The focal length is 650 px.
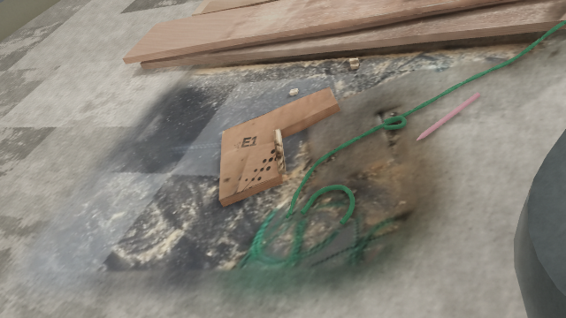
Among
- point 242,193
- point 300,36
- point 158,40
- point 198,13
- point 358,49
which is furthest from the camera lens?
point 198,13

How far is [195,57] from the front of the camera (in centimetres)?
157.6

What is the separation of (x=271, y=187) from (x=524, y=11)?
55.2 cm

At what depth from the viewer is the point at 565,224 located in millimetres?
471

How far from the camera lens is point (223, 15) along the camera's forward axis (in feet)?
5.497

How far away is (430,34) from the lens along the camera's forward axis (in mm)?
1227

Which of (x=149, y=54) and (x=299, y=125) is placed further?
(x=149, y=54)

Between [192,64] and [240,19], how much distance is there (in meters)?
0.162

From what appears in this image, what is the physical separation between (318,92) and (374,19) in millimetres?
212

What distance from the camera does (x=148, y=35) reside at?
1.765m

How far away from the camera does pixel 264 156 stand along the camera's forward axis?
1.151 metres

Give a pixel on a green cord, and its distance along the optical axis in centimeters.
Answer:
[482, 73], 111.2 centimeters

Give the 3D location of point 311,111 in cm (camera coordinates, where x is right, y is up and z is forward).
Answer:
(5.3, 8.8, 120.2)

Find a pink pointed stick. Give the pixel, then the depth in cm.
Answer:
(453, 113), 105.7 cm

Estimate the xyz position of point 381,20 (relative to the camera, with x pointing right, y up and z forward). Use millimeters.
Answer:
(201, 283, 1325)

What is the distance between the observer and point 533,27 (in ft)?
3.678

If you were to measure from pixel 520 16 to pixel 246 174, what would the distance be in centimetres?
56.0

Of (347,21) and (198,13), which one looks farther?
(198,13)

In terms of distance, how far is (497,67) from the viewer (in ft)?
3.648
